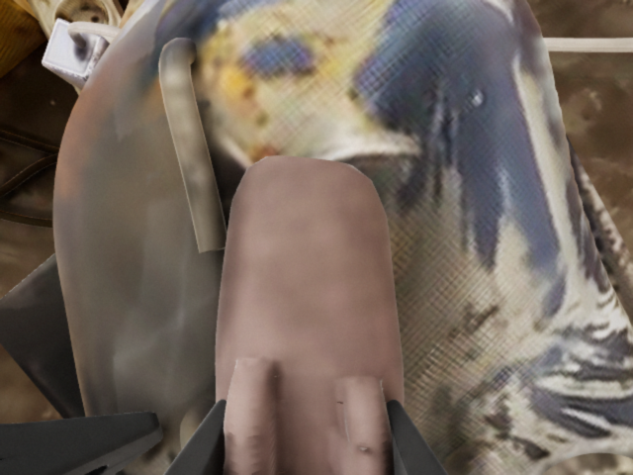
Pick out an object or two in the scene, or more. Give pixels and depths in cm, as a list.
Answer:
- white power cord [612, 44]: 26.6 cm

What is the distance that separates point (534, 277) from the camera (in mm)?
168

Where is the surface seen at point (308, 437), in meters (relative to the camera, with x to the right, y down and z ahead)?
(-0.002, 0.041, 0.100)

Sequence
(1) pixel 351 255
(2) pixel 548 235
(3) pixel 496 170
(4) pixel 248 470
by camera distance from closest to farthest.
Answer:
(4) pixel 248 470
(1) pixel 351 255
(3) pixel 496 170
(2) pixel 548 235

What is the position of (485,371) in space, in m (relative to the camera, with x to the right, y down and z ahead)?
(0.056, 0.045, 0.164)

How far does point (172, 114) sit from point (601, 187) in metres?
0.481

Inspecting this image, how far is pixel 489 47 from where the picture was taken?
159 mm

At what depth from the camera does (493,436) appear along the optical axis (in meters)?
0.180

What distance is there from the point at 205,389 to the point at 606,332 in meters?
0.158

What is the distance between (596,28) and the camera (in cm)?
48.3

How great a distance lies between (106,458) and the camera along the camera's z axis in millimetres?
121

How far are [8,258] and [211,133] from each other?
0.439 meters

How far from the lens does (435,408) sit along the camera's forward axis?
0.521ft

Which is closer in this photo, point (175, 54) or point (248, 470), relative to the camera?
point (248, 470)

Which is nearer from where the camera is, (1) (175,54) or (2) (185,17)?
(1) (175,54)

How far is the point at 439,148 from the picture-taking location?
0.142m

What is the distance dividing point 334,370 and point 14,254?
0.477 m

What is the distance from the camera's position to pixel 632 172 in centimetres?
48.3
